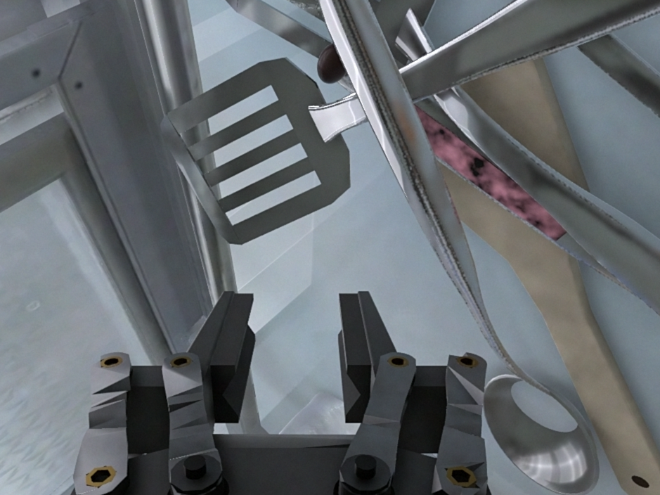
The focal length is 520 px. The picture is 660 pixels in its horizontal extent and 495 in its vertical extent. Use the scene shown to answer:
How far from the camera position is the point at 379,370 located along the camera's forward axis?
0.144m

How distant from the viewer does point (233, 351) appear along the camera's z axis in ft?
0.537

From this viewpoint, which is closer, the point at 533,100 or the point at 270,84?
the point at 533,100

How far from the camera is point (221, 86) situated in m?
0.246

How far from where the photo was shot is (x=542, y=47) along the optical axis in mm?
146

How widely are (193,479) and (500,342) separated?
0.178 m

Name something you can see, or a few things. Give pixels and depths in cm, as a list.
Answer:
- plain steel ladle (379, 95): 15.5 cm

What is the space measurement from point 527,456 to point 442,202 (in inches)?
9.02

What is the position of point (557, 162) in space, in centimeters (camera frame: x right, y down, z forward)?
(8.7, -3.2, 20.6)

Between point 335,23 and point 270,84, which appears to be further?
point 270,84

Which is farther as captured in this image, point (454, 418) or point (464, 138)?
point (464, 138)

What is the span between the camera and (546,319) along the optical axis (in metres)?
0.261

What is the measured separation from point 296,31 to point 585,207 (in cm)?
14.6

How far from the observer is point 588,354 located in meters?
0.255

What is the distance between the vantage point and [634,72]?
153 mm

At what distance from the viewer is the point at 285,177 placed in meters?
0.255

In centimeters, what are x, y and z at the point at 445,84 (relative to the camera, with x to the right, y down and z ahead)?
(3.6, -5.1, 16.9)

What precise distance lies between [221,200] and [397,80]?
149mm
